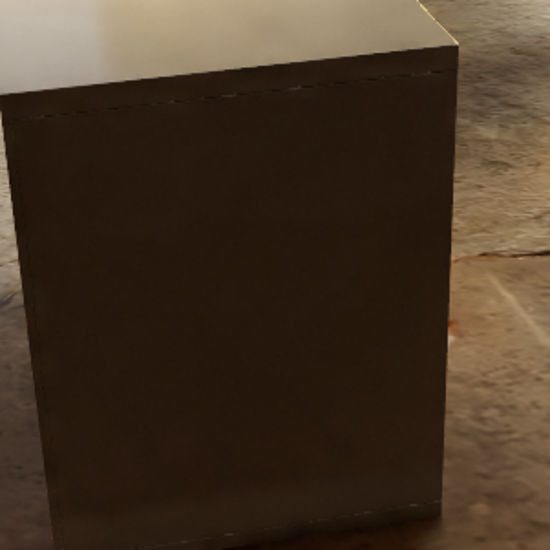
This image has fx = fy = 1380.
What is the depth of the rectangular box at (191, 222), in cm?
76.9
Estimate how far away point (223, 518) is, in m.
0.84
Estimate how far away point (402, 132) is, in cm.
75.2
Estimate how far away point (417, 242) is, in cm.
78.4
